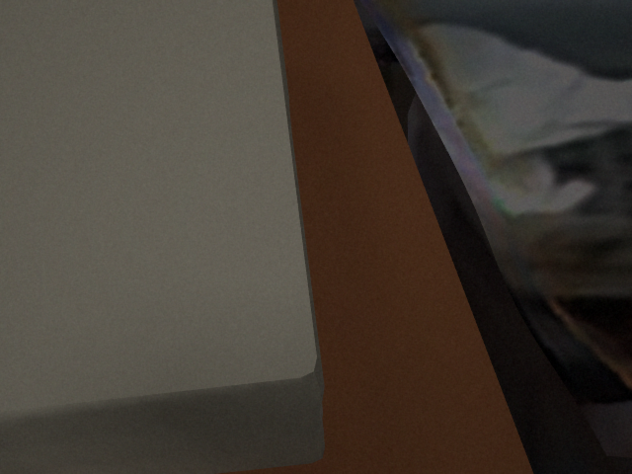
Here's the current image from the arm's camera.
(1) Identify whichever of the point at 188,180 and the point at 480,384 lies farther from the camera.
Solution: point at 480,384
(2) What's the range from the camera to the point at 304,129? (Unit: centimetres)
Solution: 27.9
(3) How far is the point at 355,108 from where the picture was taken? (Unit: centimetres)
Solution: 28.2
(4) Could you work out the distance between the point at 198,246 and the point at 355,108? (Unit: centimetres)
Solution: 11.5
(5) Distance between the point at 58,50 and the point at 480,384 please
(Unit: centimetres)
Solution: 14.2
